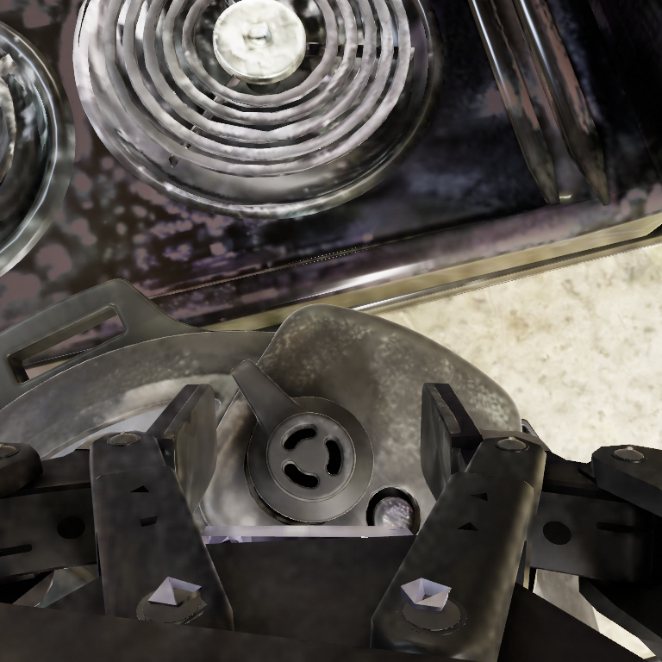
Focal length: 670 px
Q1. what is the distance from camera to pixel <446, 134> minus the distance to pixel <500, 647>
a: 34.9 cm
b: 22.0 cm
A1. a: 34.9 cm

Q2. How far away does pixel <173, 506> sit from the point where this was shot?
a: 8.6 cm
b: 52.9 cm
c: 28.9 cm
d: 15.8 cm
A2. a: 8.6 cm

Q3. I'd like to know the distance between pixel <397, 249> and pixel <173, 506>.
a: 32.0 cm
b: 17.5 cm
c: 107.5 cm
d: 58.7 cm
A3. a: 32.0 cm

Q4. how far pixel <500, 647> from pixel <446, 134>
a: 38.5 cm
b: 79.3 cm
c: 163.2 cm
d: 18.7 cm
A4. a: 38.5 cm

